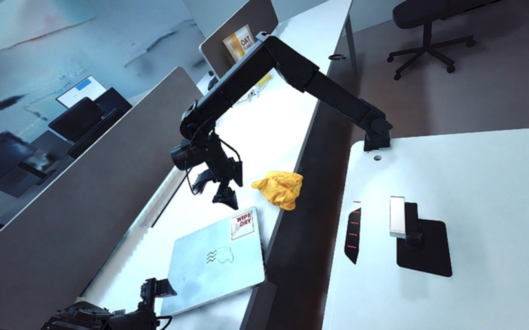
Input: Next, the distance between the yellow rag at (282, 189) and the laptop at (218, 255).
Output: Approximately 10.5 inches
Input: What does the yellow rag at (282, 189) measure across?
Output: Approximately 6.0 inches
